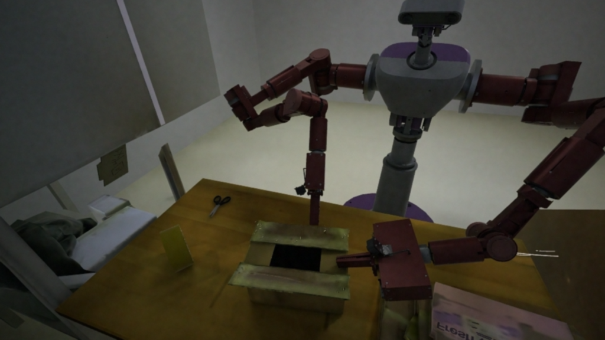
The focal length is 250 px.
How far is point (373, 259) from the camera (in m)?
0.506
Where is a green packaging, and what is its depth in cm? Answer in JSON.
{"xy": [410, 330], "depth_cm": 53.6}
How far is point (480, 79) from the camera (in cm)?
77.8
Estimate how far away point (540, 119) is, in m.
0.731
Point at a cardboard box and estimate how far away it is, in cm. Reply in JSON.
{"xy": [270, 259], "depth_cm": 56.8}
